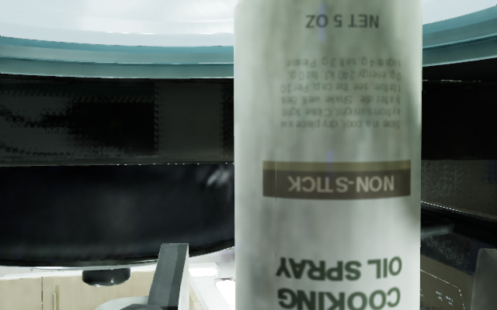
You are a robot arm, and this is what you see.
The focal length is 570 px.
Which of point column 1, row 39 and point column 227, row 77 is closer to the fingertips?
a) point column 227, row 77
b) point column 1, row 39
a)
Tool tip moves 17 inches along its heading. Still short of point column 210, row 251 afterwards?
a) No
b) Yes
a)
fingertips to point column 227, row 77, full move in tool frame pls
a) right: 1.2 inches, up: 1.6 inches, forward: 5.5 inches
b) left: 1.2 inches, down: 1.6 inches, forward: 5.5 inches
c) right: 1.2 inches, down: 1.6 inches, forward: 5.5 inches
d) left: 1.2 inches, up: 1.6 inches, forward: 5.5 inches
d)
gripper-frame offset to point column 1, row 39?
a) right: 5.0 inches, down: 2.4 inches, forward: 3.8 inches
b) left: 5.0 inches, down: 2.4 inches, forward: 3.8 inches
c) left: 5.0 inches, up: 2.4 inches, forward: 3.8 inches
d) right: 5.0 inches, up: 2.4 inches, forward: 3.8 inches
c)
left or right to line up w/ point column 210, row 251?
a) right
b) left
b)
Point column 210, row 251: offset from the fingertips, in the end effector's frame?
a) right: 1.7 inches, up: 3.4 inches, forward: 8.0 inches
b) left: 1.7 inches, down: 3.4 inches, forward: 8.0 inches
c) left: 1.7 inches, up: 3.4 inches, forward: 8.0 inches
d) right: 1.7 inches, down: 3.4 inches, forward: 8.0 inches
b)
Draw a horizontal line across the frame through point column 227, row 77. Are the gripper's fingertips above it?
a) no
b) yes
a)
